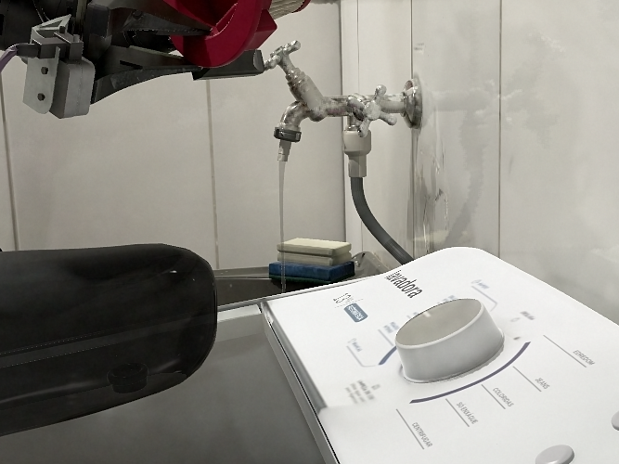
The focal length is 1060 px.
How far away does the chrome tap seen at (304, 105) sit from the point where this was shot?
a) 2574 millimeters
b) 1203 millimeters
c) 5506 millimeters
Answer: b) 1203 millimeters
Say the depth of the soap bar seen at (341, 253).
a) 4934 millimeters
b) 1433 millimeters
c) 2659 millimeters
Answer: b) 1433 millimeters
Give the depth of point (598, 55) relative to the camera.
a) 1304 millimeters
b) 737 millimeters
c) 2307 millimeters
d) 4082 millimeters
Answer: b) 737 millimeters
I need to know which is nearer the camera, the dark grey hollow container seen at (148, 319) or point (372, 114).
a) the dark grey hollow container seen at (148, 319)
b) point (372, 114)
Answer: a) the dark grey hollow container seen at (148, 319)
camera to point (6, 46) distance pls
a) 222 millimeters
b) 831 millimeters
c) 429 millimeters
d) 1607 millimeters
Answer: b) 831 millimeters
